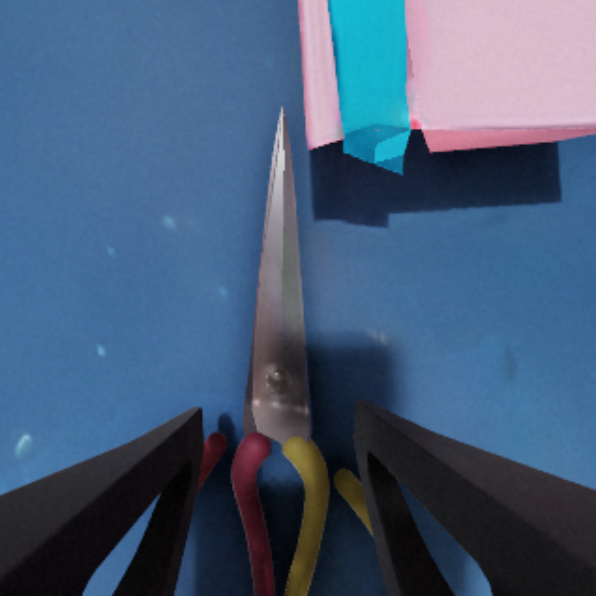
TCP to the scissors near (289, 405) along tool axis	1.6 cm.
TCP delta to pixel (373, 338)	Right: 3.5 cm, up: 1.5 cm, forward: 2.9 cm.
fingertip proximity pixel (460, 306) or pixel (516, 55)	Pixel (460, 306).
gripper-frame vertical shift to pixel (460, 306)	Up: 2.7 cm.
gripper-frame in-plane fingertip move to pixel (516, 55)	Right: 6.2 cm, up: 10.1 cm.
